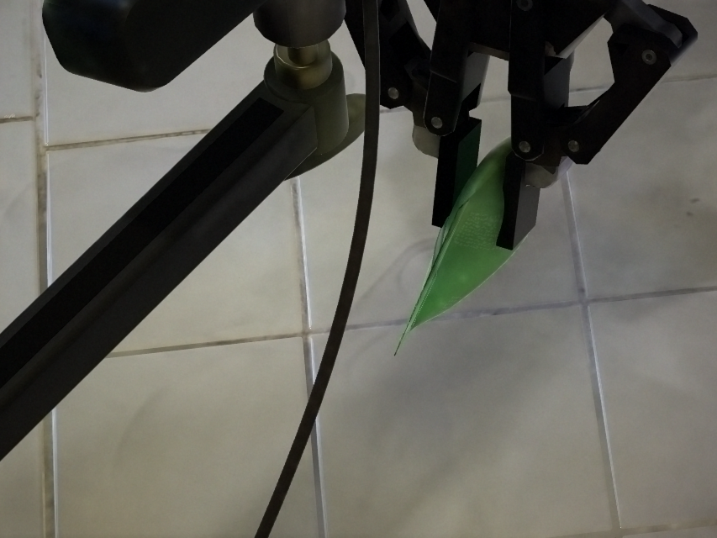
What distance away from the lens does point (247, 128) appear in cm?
102.0

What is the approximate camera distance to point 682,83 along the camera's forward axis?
57.04 inches

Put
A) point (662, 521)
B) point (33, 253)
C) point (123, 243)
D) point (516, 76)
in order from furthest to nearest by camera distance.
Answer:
point (33, 253) > point (662, 521) > point (516, 76) > point (123, 243)

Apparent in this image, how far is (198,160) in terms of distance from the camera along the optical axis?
1013 mm

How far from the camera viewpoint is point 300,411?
135.8 cm

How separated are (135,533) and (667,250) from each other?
0.803 feet

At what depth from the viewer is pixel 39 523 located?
133.4 centimetres

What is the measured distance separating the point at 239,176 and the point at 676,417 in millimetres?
378

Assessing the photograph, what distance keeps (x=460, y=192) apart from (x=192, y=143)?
22.2cm

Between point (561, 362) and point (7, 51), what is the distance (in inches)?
11.49

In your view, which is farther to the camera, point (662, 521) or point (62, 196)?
point (62, 196)

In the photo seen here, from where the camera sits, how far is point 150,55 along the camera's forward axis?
2.964 ft

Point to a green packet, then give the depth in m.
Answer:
(472, 211), 1.229 m

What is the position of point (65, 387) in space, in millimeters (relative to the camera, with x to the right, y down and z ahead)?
(-83, 34, 984)

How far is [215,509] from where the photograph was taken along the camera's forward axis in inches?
52.44

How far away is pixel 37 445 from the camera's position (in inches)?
53.43

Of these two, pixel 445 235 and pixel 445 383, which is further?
pixel 445 383

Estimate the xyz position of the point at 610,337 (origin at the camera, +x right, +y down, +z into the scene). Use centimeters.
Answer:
(9.9, 2.7, 136.9)
